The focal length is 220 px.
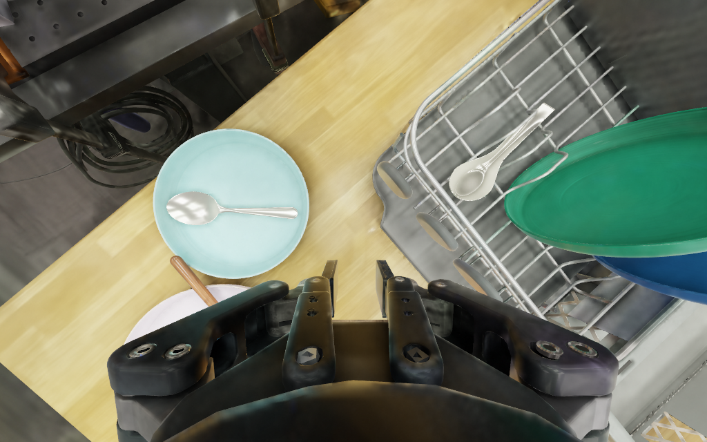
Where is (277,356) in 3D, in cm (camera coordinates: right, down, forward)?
(-2.0, 3.7, 5.9)

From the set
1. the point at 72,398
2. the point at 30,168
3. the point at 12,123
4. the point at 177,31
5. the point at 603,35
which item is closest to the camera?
the point at 12,123

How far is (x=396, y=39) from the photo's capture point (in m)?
0.304

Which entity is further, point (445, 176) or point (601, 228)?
point (445, 176)

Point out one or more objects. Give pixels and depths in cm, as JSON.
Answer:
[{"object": "turquoise plate", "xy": [195, 164], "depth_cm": 28.6}, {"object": "silver spoon", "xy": [204, 211], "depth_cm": 28.9}, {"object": "loose cable", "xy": [78, 159], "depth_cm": 28.9}, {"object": "brown wooden spoon", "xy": [199, 287], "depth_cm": 26.5}]

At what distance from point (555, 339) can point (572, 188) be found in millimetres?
270

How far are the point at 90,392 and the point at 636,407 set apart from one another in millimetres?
816

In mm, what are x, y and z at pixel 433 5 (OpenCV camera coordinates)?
(112, -299, 306)

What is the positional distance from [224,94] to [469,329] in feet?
1.796

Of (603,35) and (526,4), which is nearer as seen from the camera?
(603,35)

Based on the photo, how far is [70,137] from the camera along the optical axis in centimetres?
24.1

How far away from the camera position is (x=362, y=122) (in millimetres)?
305

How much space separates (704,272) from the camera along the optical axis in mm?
194

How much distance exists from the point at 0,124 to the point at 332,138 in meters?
0.296

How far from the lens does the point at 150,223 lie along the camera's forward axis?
0.287 metres

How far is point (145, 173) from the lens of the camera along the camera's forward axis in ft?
3.106

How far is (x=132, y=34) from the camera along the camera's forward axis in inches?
9.25

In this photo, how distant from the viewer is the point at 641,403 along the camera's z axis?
1.187 feet
